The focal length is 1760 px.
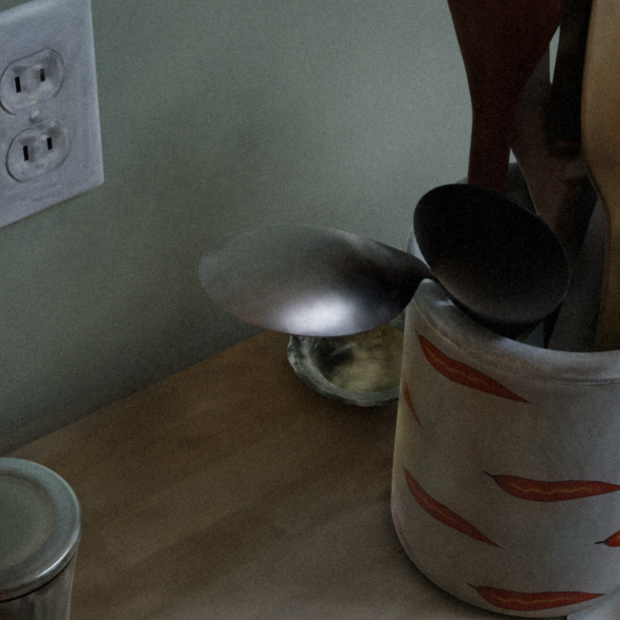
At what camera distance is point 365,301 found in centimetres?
69.2

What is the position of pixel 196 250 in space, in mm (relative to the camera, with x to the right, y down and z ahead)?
(-61, -32, 942)

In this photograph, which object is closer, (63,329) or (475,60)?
(475,60)

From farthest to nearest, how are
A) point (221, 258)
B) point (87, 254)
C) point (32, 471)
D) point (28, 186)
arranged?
point (87, 254) > point (28, 186) > point (221, 258) > point (32, 471)

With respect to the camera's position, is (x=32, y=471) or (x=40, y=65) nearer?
(x=32, y=471)

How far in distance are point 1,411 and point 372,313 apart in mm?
299

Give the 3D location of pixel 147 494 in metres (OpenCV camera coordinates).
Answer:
(-0.083, 0.095, 0.903)

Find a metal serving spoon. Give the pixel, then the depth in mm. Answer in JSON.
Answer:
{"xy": [257, 266], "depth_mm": 682}

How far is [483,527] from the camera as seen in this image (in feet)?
2.667

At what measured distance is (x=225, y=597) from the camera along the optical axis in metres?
0.856

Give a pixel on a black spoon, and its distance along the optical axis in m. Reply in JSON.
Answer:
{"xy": [460, 243], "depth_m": 0.680}

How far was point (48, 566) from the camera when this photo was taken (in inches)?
24.14

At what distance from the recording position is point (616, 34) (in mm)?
753

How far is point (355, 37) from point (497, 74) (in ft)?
0.512

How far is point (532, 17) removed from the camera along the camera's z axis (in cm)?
76.3

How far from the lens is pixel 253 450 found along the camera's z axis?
928 mm

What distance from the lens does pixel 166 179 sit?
89.6 centimetres

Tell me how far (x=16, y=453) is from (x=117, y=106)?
19.9 centimetres

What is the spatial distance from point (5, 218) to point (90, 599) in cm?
18.8
